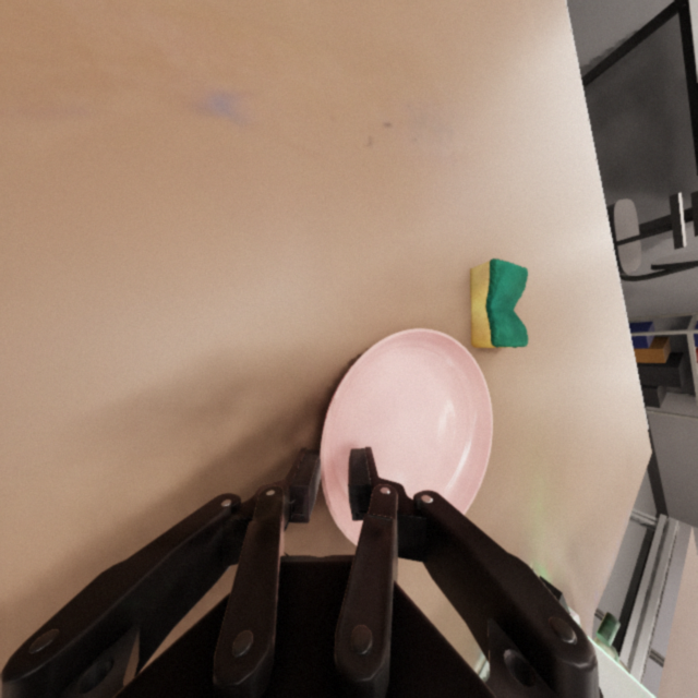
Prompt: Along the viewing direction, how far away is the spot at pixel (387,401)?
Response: 0.197 m

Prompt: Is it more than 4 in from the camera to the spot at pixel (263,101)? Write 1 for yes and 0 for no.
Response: 1

